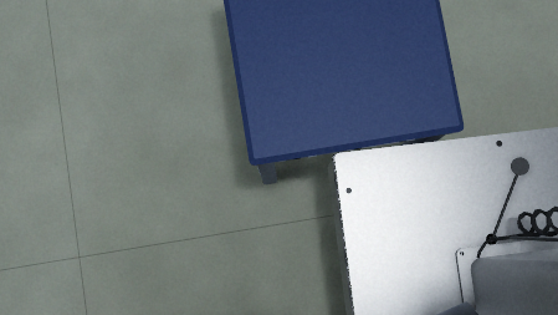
the depth at the spot at column 500, row 136?
A) 1194 mm B) 2430 mm C) 10072 mm D) 4948 mm
Answer: A)
Tell me the distance between the camera and the spot at column 456, row 260.
A) 1167 mm B) 1788 mm
Answer: A)
distance from the spot at column 502, row 239 to the spot at column 436, row 248?
A) 98 mm B) 51 mm C) 189 mm D) 363 mm
Answer: A)
Are the camera and the spot at column 337, row 79 more than 700 mm apart?
A) Yes B) No
Answer: A)
Tell me the distance from the viewpoint to the spot at column 502, row 239.
A) 665 mm B) 1147 mm
Answer: B)
Could you estimate how far the spot at column 436, row 248 is from the camera?
A) 1174 mm B) 2219 mm C) 329 mm D) 621 mm
Answer: A)
How much distance separates the camera from the spot at column 518, row 166?
A) 532 mm B) 794 mm C) 1185 mm D) 1769 mm
Answer: C)
